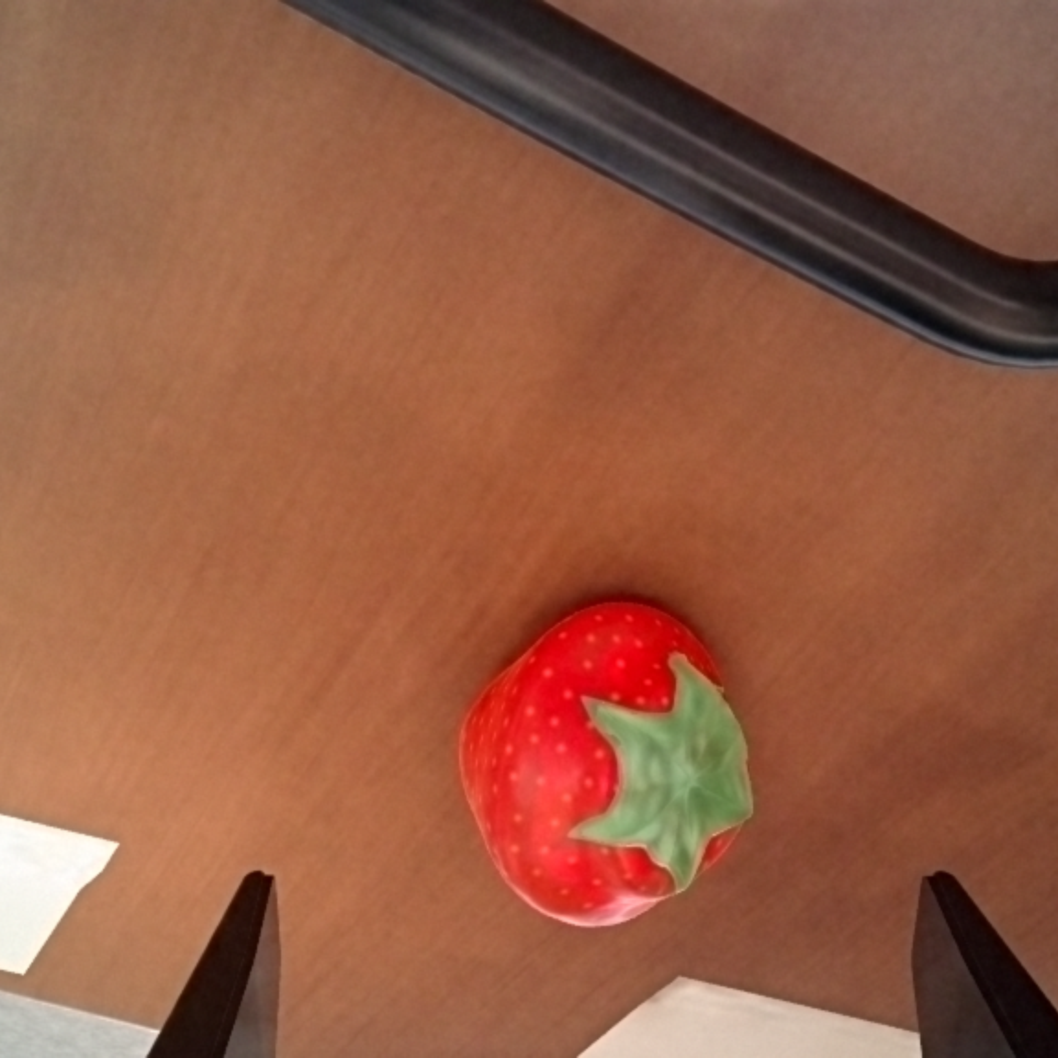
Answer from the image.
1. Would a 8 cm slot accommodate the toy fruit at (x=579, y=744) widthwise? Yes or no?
yes
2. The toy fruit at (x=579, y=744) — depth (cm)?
From the lens, the toy fruit at (x=579, y=744) is about 18.1 cm away.
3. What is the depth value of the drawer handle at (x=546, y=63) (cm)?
Looking through the camera, the drawer handle at (x=546, y=63) is about 10.4 cm away.
